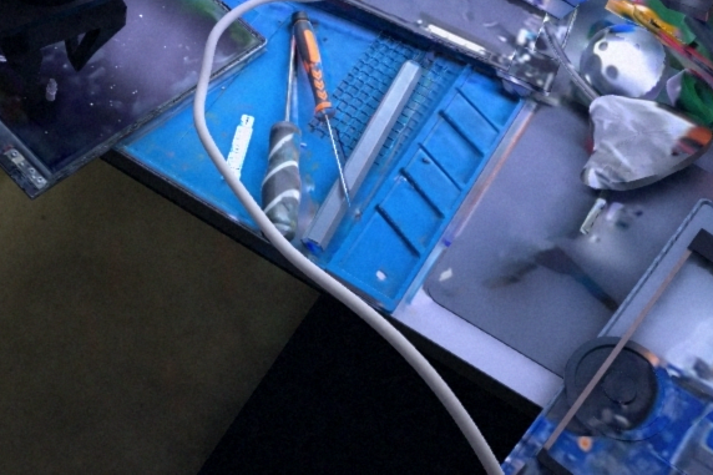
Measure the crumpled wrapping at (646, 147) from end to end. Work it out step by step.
True span ≈ 7.8 cm
Edge pixels: (591, 139), (702, 155)
Span in pixels = √((702 - 591)² + (155 - 139)²) = 112 px
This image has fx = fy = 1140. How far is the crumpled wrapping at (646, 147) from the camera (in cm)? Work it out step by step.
Distance = focal length · true span / span in pixels = 1140 · 7.8 / 112 = 79.4 cm
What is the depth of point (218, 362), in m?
1.525
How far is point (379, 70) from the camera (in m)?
0.851
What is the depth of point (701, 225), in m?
0.781
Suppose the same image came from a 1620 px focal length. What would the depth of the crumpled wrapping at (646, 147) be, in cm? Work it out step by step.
Distance = focal length · true span / span in pixels = 1620 · 7.8 / 112 = 112.8 cm
